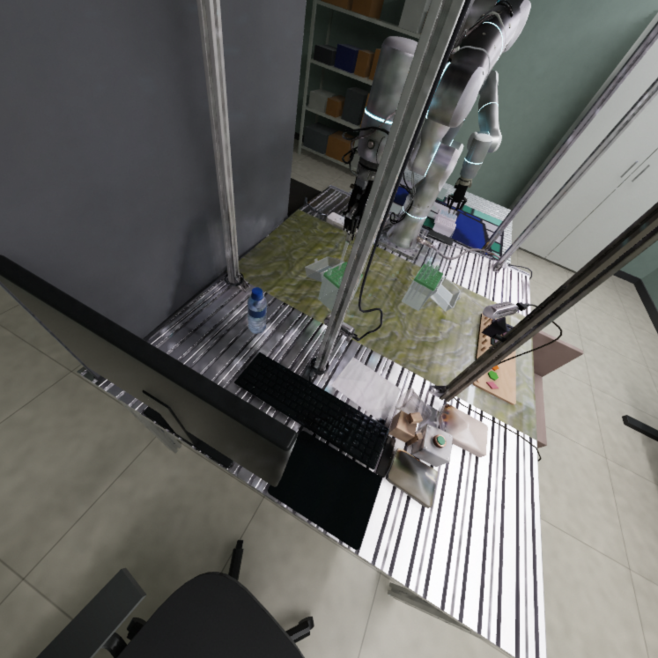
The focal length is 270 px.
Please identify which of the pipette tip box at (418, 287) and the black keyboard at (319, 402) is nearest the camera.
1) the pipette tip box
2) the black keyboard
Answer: 2)
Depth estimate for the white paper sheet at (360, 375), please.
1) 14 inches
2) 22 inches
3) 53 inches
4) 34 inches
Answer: 4)
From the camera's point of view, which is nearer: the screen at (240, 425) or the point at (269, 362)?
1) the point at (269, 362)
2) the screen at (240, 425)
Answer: 2)
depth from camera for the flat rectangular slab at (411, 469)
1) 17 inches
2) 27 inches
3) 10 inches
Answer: 2)
